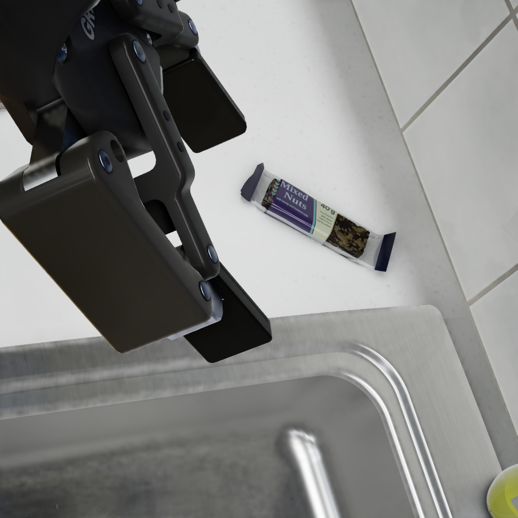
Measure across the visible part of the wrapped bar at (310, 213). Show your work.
Real size ≈ 15.7 cm
Opposite edges: (246, 180), (390, 255)
Size in pixels = sqrt((390 - 246)^2 + (255 - 180)^2) = 162 px
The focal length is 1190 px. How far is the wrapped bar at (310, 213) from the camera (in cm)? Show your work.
Depth = focal length * real size / size in pixels = 1190 * 15.7 / 162 = 115.3 cm
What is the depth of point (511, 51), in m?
1.092
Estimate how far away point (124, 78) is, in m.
0.309
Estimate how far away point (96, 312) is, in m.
0.295
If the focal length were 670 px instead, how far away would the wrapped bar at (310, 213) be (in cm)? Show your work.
Depth = focal length * real size / size in pixels = 670 * 15.7 / 162 = 64.9 cm
